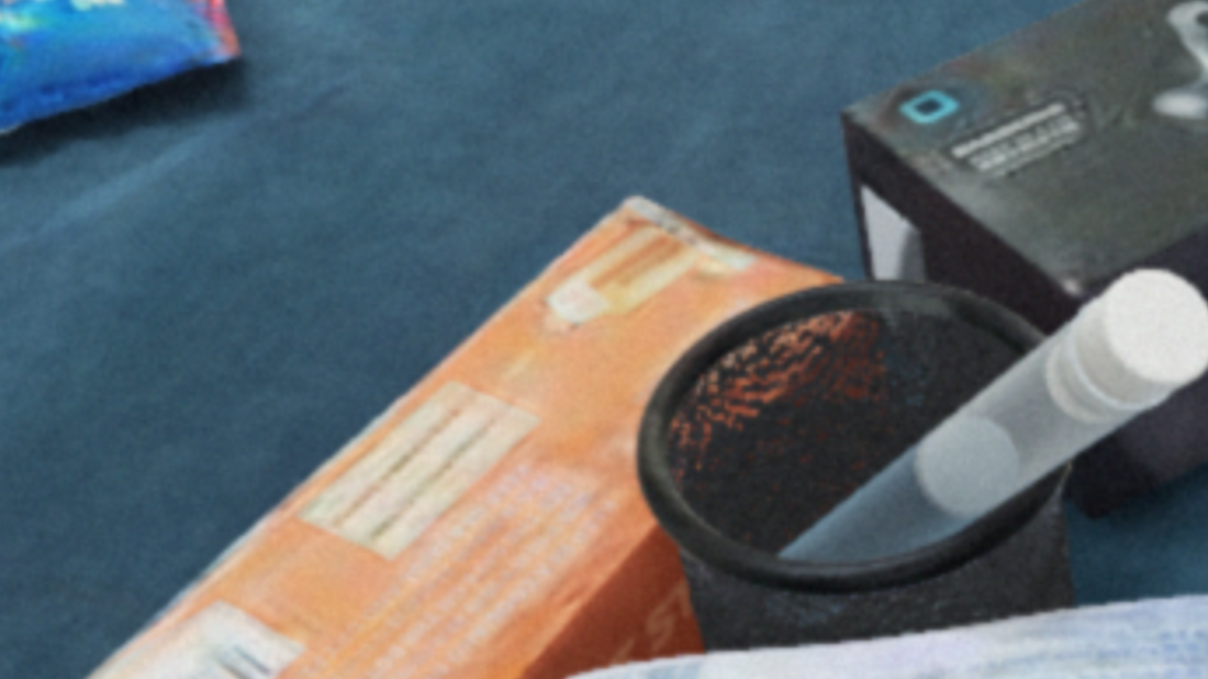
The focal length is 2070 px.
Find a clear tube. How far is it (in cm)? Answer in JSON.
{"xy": [1027, 418], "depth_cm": 34.9}
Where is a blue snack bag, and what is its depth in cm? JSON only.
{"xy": [103, 5], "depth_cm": 75.2}
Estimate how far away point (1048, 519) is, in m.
0.423
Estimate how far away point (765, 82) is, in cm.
69.4
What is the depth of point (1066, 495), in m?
0.516
